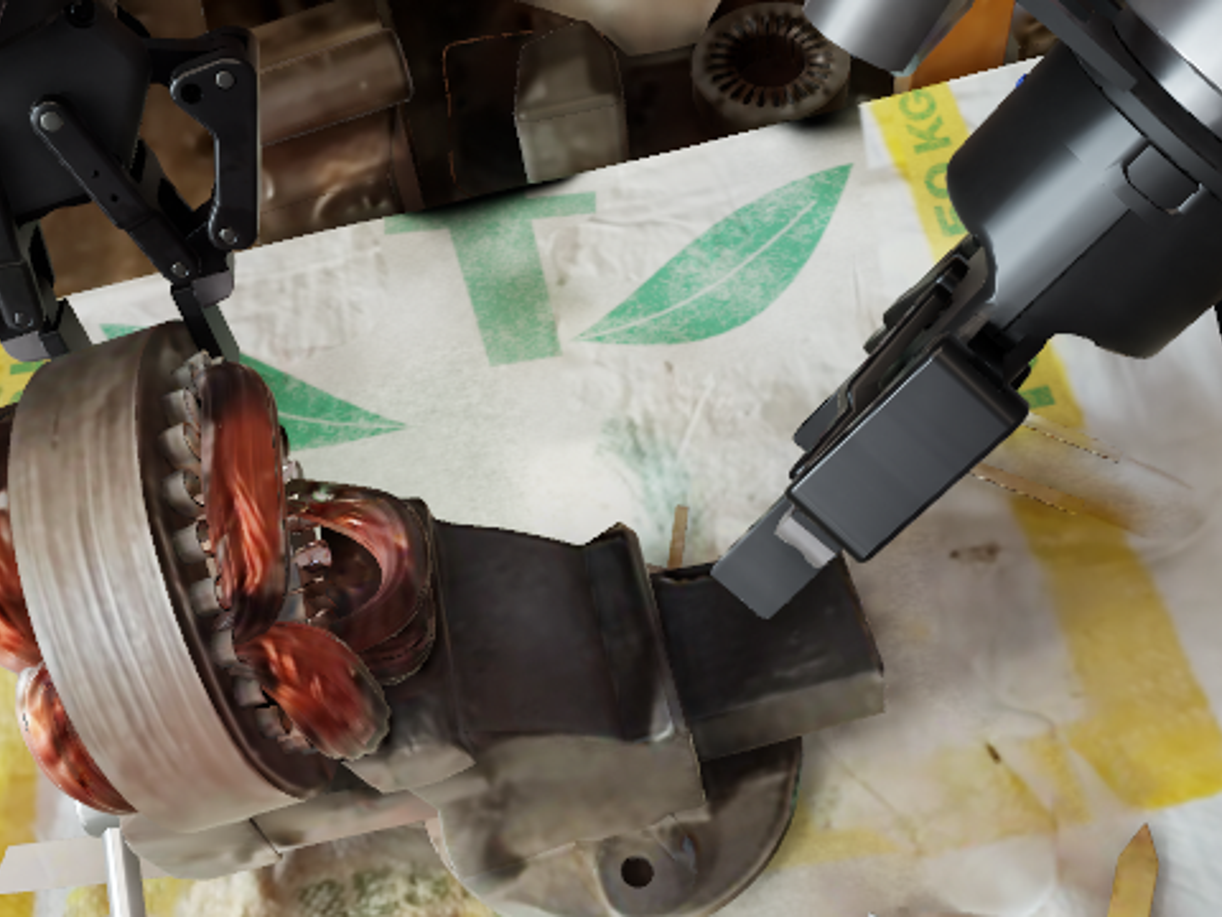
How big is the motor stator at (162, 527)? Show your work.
Actual span ≈ 14.8 cm
Opposite edges: (63, 354), (317, 797)
Span in pixels = √((317 - 63)² + (797 - 354)²) = 511 px
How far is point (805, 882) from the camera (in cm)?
56.2
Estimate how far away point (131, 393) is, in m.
0.377
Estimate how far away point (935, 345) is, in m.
0.330
